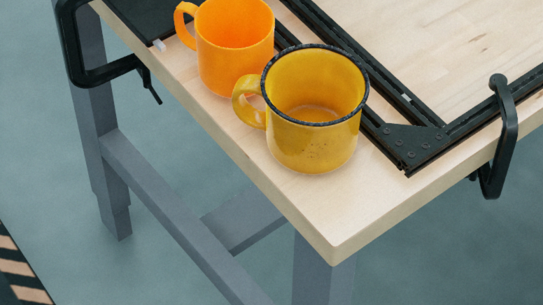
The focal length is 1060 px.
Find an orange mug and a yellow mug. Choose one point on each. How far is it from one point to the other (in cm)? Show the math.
Orange mug: at (248, 42), depth ≈ 120.6 cm
Yellow mug: at (323, 96), depth ≈ 115.7 cm
Offset across the image ≈ 10.9 cm
Depth offset = 120.6 - 115.7 = 4.9 cm
Straight-line distance = sqrt(offset across the image^2 + depth offset^2) = sqrt(10.9^2 + 4.9^2) = 12.0 cm
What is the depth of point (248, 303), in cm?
158.5
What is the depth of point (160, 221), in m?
1.71
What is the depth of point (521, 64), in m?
1.24
